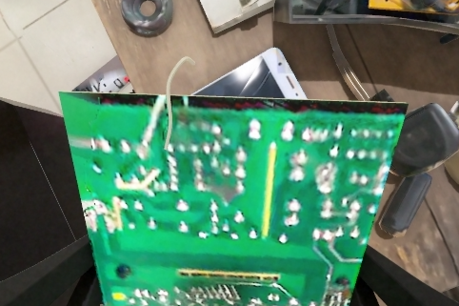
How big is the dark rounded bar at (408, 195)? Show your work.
Actual size ≈ 5.5 cm
Edges: (388, 233), (420, 174)
Size in pixels = √((420 − 388)² + (233 − 174)²) = 67 px
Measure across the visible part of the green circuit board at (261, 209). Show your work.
Actual size ≈ 9.3 cm
Edges: (83, 209), (377, 209)
Size in pixels = 377 − 83 = 294 px
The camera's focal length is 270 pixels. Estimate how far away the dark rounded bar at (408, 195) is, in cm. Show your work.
Depth = focal length × actual size / size in pixels = 270 × 5.5 / 67 = 22.2 cm
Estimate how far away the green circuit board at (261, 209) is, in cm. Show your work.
Depth = focal length × actual size / size in pixels = 270 × 9.3 / 294 = 8.5 cm
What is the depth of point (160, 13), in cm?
23.9
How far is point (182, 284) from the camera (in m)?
0.10
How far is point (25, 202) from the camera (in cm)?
53.7
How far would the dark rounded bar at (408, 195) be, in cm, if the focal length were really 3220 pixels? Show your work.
Depth = focal length × actual size / size in pixels = 3220 × 5.5 / 67 = 264.3 cm
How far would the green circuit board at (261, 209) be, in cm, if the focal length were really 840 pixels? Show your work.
Depth = focal length × actual size / size in pixels = 840 × 9.3 / 294 = 26.6 cm
